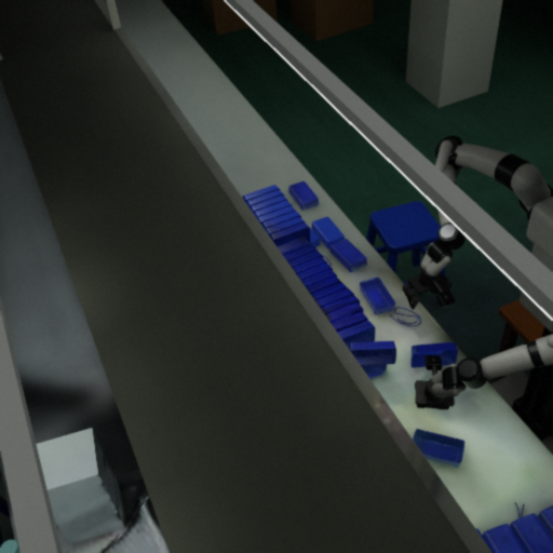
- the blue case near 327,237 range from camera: 261 cm
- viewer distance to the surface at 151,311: 189 cm
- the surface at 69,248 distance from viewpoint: 210 cm
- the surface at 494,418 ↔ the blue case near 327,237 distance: 92 cm
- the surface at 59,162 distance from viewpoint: 243 cm
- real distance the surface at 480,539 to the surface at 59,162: 182 cm
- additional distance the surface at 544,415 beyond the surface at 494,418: 50 cm
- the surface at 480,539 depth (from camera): 139 cm
